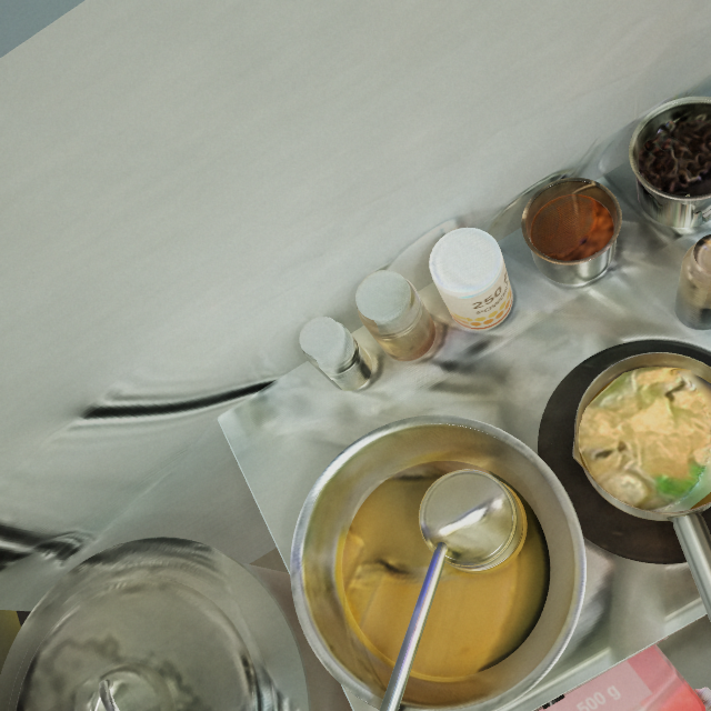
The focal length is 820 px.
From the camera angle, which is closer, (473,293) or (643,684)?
(473,293)

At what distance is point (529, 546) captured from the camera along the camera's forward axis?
103.3 cm

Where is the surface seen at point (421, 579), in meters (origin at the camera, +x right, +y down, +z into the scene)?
(0.085, 0.289, 1.057)

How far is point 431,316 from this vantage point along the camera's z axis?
1201mm

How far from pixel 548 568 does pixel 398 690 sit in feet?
0.790

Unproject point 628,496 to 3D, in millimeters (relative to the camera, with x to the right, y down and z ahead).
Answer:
(335, 173, 1005)

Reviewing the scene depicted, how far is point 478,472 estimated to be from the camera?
3.290 feet

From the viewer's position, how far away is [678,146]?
3.632 feet

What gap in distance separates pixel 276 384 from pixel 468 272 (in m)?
0.359

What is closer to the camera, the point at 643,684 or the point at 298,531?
the point at 298,531

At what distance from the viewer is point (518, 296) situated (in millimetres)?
1173

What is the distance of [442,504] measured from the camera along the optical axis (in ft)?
3.269

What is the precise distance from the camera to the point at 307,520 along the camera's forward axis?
104.1 centimetres

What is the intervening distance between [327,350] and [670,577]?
20.07 inches

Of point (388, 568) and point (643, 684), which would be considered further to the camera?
point (643, 684)

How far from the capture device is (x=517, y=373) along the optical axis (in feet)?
3.730

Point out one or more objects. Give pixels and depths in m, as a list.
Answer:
- long steel dipper [454, 526]: 0.985 m

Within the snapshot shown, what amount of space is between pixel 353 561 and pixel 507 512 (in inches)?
9.13
